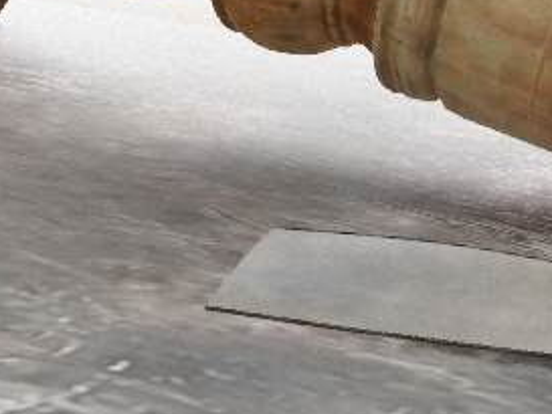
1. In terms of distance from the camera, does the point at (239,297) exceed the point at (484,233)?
No
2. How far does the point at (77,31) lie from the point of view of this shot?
About 767 mm
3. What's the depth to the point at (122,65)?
About 617 mm
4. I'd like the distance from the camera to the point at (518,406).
About 203 mm
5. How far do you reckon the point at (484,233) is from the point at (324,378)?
About 137 mm
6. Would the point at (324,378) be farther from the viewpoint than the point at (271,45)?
No
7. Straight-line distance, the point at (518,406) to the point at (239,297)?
About 71 mm
